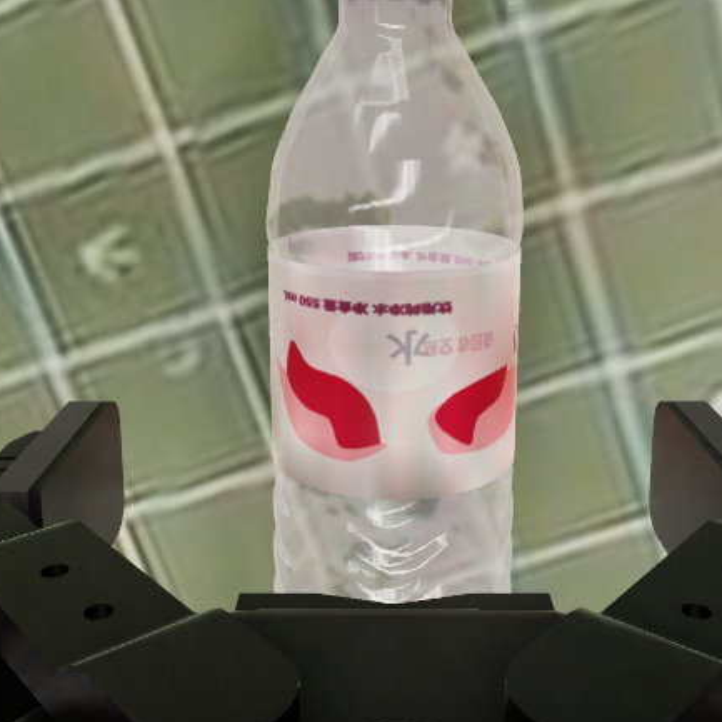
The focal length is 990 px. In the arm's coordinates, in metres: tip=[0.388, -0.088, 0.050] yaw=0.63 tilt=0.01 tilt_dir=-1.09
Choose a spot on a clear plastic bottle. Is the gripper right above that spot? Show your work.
Clear plastic bottle: pixel (374, 235)
Where the gripper would land: (384, 362)
Offset right in the image ≈ -0.002 m
Offset up in the image ≈ 0.028 m
Image right, in the arm's axes = (cos(yaw), sin(yaw)) = (cos(0.63), sin(0.63)) = (0.808, 0.589)
Image up, in the arm's axes = (-sin(yaw), cos(yaw)) = (-0.589, 0.808)
Move = offset right × image right + offset up × image up = -0.002 × (0.808, 0.589) + 0.028 × (-0.589, 0.808) = (-0.018, 0.021) m
Goal = tip + move = (0.388, -0.088) + (-0.018, 0.021) = (0.370, -0.067) m
Distance to move = √((-0.018)² + 0.021²) = 0.028 m
Lined up (within 0.02 m)? 0.028 ≥ 0.02, so no
